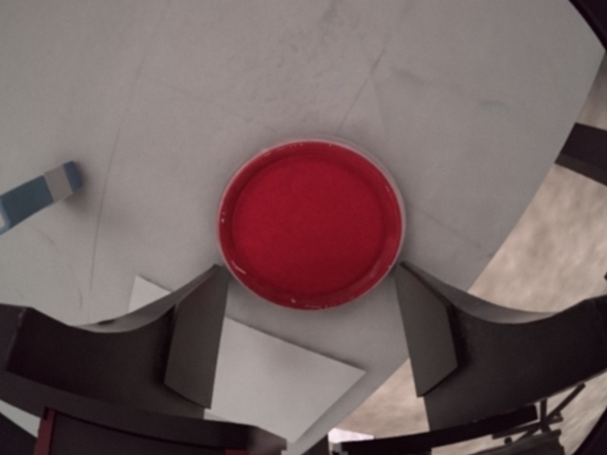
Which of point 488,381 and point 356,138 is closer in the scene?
point 488,381

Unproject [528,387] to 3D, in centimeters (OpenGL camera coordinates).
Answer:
(4.7, -3.3, -4.9)

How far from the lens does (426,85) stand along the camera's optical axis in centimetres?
11.8

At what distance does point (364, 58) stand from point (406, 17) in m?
0.027

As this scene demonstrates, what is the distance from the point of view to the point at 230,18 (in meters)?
0.107

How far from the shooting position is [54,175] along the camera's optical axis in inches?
4.49

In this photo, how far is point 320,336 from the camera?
0.172m

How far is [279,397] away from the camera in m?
0.194

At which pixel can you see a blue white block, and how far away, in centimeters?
[75, 175], 12.9 centimeters

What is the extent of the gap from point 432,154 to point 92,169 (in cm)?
16.3

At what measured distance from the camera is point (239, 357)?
17.8cm

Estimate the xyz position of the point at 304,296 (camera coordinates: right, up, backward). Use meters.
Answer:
(0.000, -0.032, -0.146)

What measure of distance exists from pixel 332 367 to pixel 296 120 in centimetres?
14.1

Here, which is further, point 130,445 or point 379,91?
point 379,91

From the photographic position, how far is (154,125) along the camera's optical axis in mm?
125

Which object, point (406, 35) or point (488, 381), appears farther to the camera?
point (406, 35)

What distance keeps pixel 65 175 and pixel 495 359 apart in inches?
7.16

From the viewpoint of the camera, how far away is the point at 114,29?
4.16 inches
